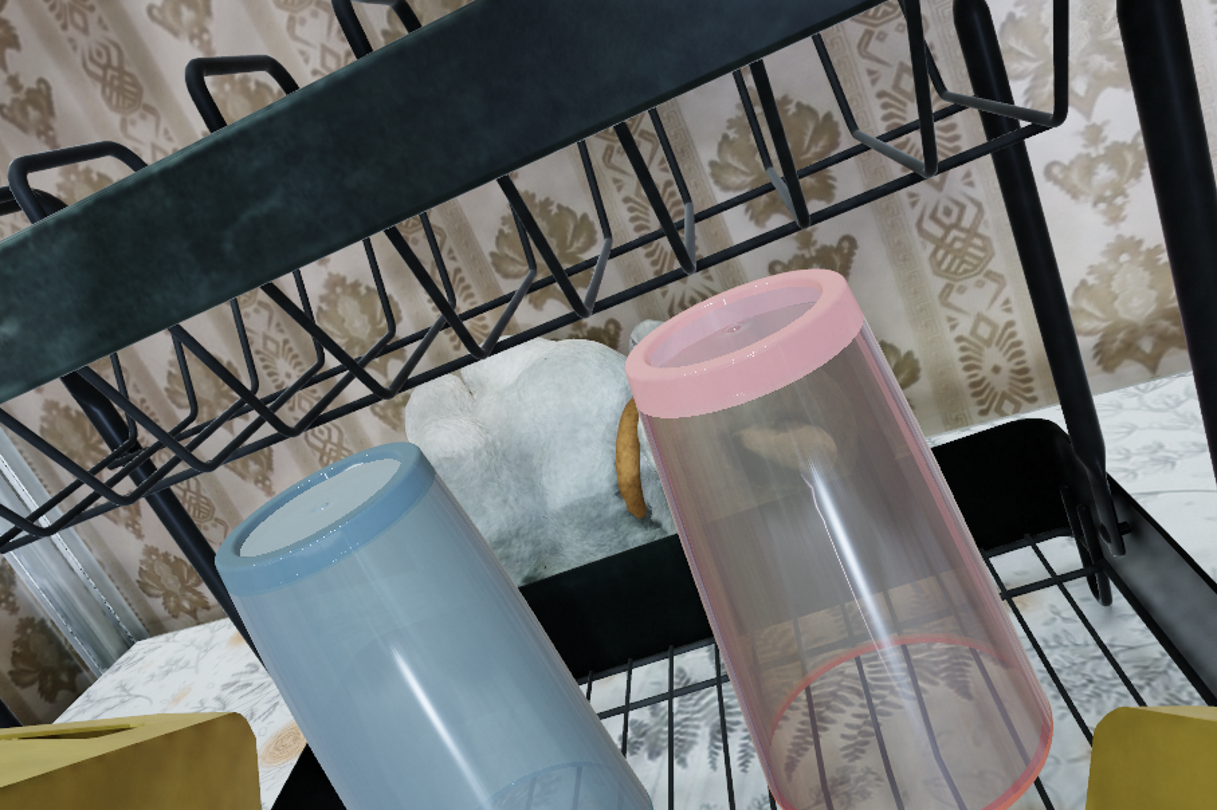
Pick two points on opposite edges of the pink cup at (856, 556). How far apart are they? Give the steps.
Actual span ~ 7.1 cm
Edge pixels: (709, 625), (959, 509)
Apparent span = sqrt((959 - 709)**2 + (625 - 509)**2) = 276 px
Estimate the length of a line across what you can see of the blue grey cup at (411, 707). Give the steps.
Actual span ~ 7.1 cm
Edge pixels: (320, 766), (541, 626)
Apparent span = sqrt((541 - 320)**2 + (766 - 626)**2) = 262 px
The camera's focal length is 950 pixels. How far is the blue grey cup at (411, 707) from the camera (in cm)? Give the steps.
Distance = focal length * actual span / apparent span = 950 * 7.1 / 262 = 25.7 cm
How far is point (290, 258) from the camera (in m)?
0.11
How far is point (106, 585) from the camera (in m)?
0.79
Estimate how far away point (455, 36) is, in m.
0.10
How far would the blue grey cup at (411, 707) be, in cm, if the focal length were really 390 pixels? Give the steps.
Distance = focal length * actual span / apparent span = 390 * 7.1 / 262 = 10.6 cm
